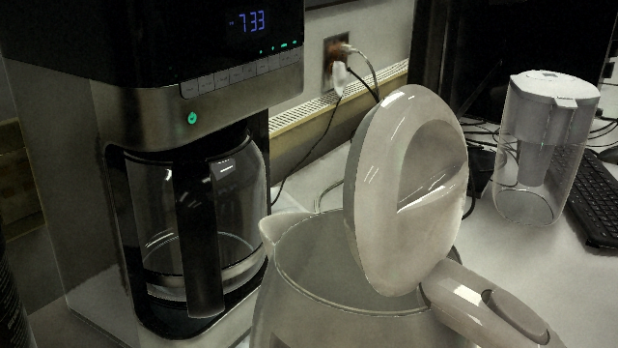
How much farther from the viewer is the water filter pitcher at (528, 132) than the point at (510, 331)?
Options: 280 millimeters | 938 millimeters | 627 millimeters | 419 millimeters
627 millimeters
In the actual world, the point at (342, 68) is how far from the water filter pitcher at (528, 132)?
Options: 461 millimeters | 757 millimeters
461 millimeters
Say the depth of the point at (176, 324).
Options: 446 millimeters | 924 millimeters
446 millimeters
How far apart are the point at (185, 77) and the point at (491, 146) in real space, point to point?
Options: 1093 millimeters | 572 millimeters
1093 millimeters
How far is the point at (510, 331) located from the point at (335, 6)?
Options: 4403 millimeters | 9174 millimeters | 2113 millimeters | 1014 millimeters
1014 millimeters
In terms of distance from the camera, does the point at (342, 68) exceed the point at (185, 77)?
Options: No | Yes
Yes
